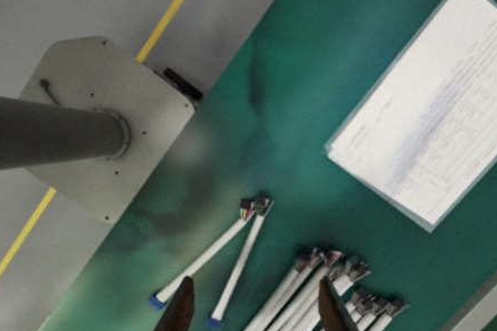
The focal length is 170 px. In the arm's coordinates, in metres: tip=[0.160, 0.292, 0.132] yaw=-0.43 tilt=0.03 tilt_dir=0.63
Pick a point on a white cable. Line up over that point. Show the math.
White cable: pixel (239, 224)
Where the gripper would land: (255, 208)
Gap right in the picture ≈ -0.025 m
Gap up in the picture ≈ -0.026 m
Picture right, in the arm's axes = (cos(yaw), sin(yaw)) = (cos(-0.43), sin(-0.43)) = (0.909, -0.417)
Picture up, in the arm's axes = (-sin(yaw), cos(yaw)) = (0.417, 0.909)
Move = gap right × picture right + gap up × picture up = -0.025 × (0.909, -0.417) + (-0.026) × (0.417, 0.909) = (-0.034, -0.013) m
Goal = tip + move = (0.160, 0.292) + (-0.034, -0.013) = (0.126, 0.279) m
Length of the move = √((-0.034)² + (-0.013)²) = 0.036 m
Lined up before moving (within 0.02 m)? 0.036 ≥ 0.02, so no
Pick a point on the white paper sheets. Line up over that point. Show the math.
White paper sheets: pixel (460, 132)
Where the gripper would land: (255, 208)
Gap right in the picture ≈ 0.306 m
Gap up in the picture ≈ 0.114 m
Picture right, in the arm's axes = (cos(yaw), sin(yaw)) = (cos(-0.43), sin(-0.43)) = (0.909, -0.417)
Picture up, in the arm's axes = (-sin(yaw), cos(yaw)) = (0.417, 0.909)
Move = gap right × picture right + gap up × picture up = 0.306 × (0.909, -0.417) + 0.114 × (0.417, 0.909) = (0.326, -0.024) m
Goal = tip + move = (0.160, 0.292) + (0.326, -0.024) = (0.486, 0.268) m
Length of the move = √(0.326² + (-0.024)²) = 0.327 m
Lined up before moving (within 0.02 m)? 0.327 ≥ 0.02, so no
